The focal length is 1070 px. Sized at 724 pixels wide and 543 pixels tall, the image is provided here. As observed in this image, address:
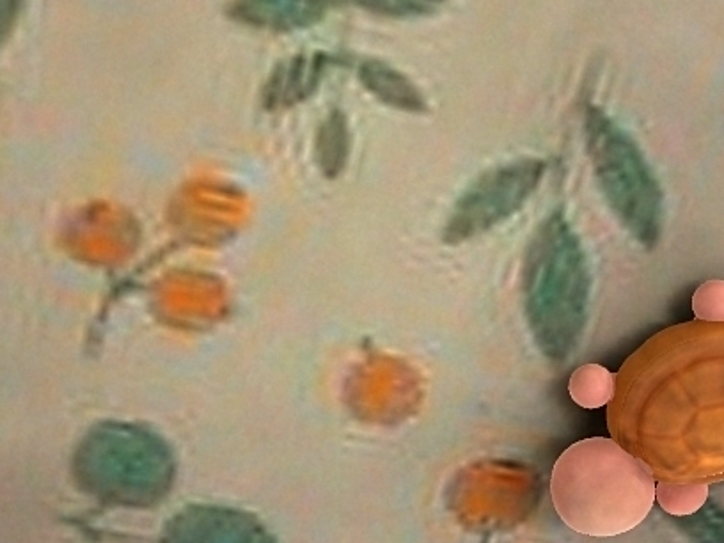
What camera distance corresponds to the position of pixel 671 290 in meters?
0.30

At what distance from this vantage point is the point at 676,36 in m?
0.28

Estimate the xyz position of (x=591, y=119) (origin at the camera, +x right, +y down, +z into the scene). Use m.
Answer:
(0.061, -0.040, 0.284)

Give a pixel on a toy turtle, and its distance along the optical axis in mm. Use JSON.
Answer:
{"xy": [716, 393], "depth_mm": 286}

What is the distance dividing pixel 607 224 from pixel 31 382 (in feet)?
0.56

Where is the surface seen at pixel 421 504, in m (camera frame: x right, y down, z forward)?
(0.018, 0.071, 0.327)

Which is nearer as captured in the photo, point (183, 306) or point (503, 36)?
point (503, 36)

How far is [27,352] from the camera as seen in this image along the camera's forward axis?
307mm

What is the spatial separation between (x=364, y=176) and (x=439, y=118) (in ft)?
0.08

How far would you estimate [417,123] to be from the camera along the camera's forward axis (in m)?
0.28

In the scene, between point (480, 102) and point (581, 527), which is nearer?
point (480, 102)

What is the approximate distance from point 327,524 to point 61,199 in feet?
0.41

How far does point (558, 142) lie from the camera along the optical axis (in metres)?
0.29

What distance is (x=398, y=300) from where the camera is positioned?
0.30 m

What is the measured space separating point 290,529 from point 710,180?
161mm

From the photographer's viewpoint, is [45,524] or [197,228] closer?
[197,228]

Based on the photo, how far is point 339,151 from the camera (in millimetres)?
286

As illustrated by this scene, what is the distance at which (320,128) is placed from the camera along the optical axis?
0.28 m
